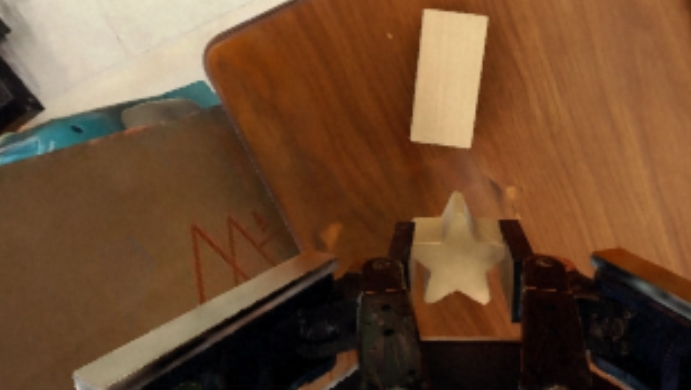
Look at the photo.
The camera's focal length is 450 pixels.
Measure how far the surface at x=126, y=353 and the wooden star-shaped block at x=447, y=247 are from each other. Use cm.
Just about 9.2 cm.

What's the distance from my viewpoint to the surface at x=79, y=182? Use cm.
It's 20.8 cm away.

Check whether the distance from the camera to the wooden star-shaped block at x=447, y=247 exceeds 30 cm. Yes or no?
No

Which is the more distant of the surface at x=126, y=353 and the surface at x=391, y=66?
The surface at x=391, y=66 is farther.

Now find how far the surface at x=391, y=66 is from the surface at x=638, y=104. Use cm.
About 13.1 cm.

